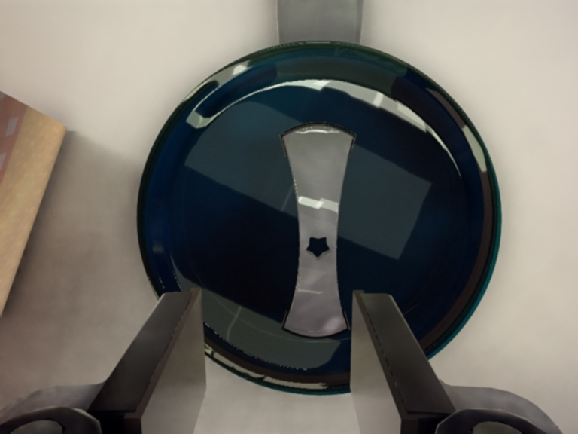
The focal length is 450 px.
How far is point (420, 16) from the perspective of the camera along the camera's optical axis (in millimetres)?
153

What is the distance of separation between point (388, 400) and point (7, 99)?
3.92 inches

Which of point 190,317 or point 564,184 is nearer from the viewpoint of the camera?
point 190,317

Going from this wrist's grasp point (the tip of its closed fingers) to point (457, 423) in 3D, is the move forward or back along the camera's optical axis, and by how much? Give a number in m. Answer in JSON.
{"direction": "back", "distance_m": 0.044}

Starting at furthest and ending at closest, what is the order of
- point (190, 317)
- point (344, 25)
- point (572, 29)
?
point (572, 29) > point (344, 25) > point (190, 317)

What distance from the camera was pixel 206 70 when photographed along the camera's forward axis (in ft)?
0.519

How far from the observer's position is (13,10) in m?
0.155

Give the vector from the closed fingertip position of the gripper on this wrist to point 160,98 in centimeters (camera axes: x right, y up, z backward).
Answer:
(-4.4, 6.7, -7.2)

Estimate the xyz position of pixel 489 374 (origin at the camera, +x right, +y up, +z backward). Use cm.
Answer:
(8.2, -6.4, -18.4)

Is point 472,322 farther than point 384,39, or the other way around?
point 472,322

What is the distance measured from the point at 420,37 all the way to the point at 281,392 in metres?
0.147

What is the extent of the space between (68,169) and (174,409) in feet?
0.427

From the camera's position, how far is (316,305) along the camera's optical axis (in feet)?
0.435

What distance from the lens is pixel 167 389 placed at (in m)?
0.060

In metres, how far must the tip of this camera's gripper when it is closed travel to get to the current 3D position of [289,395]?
0.111

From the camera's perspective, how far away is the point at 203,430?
7.56 inches

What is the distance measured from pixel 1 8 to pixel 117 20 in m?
0.040

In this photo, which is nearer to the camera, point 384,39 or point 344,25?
point 344,25

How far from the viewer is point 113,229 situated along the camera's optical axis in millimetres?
172

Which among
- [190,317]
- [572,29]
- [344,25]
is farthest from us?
[572,29]

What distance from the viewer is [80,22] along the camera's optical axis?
15.5 centimetres

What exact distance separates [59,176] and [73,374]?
83mm

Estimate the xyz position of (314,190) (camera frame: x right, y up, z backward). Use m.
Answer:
(0.007, 0.007, -0.123)

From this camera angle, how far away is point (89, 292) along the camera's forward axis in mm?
178

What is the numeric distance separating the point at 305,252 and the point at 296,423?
102 mm

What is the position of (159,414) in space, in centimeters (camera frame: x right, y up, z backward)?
(-1.6, -2.5, -5.6)

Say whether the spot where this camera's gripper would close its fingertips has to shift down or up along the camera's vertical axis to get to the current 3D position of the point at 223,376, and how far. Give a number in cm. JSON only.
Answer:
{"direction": "down", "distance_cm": 4.1}
